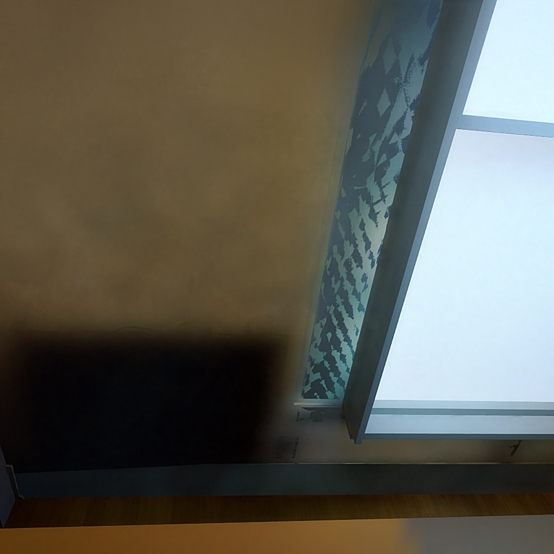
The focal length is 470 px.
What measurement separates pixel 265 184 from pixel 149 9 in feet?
1.356

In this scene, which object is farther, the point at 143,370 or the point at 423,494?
the point at 423,494

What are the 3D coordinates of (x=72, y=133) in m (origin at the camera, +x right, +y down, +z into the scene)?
(-0.432, -0.302, 0.995)

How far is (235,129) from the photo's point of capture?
1017 mm

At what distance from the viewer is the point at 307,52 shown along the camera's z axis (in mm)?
948

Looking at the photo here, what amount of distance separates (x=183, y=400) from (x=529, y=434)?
107.3 centimetres

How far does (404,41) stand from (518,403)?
1171 mm

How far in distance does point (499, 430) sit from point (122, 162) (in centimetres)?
132.5

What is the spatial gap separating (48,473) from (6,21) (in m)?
1.348

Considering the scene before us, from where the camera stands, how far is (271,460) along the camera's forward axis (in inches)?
63.96

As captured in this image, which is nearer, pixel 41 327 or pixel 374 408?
pixel 41 327

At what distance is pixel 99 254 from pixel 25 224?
17.4 centimetres

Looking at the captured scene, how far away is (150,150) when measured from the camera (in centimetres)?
102.6

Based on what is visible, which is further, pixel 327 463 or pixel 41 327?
pixel 327 463

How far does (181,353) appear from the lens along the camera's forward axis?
1339mm

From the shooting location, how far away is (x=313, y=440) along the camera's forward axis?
158.6 centimetres

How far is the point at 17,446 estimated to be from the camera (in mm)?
1485

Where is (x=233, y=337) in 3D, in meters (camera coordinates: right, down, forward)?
(-0.121, 0.169, 1.323)

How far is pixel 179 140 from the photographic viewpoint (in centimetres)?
102.0

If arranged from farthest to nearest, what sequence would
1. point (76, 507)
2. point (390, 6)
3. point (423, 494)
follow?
point (423, 494)
point (76, 507)
point (390, 6)

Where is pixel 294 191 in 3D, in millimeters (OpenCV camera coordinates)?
(40, -200, 1105)

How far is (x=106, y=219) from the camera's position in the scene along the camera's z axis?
1.103m

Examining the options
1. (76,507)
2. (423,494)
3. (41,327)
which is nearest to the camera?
(41,327)
